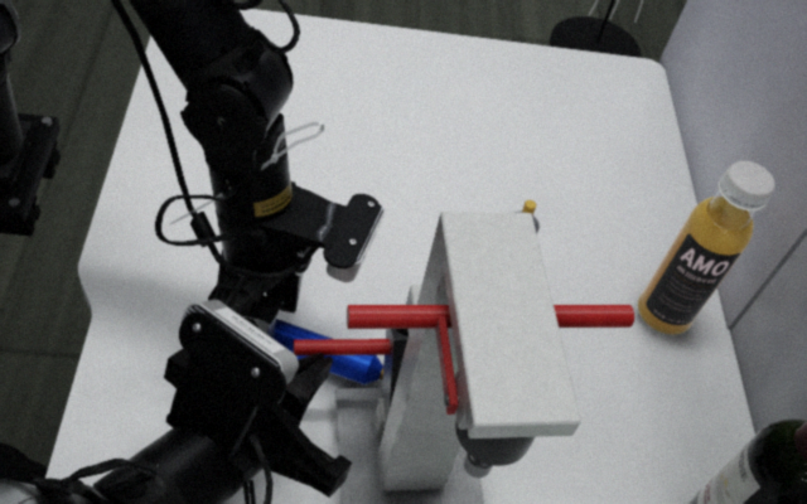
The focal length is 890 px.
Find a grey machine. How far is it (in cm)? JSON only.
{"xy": [441, 408], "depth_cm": 58.1}
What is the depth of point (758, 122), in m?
0.821
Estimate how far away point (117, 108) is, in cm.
195.0
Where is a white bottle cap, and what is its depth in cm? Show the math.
Pixel: (750, 175)
Edge pixels: (725, 173), (770, 196)
Size in the image = √((770 − 725)² + (196 − 173)²) = 51 px
True size ≈ 3.8 cm
Depth = focal length × true size ÷ size in the image = 890 × 3.8 ÷ 51 = 66.3 cm
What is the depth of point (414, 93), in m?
0.987
